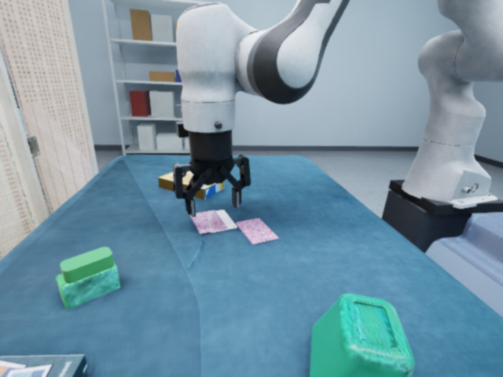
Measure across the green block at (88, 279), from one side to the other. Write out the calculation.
True span: about 6.2 cm
Opposite edges: (79, 254), (95, 298)
Span in pixels = sqrt((95 - 79)^2 + (298 - 254)^2) = 47 px
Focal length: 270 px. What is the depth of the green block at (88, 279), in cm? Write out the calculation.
Depth = focal length * true span / span in pixels = 270 * 6.2 / 47 = 35.6 cm
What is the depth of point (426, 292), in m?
0.40
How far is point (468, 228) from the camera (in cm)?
60.0
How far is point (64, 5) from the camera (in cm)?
119.0
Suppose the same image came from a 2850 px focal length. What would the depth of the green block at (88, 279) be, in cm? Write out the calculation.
Depth = focal length * true span / span in pixels = 2850 * 6.2 / 47 = 376.0 cm
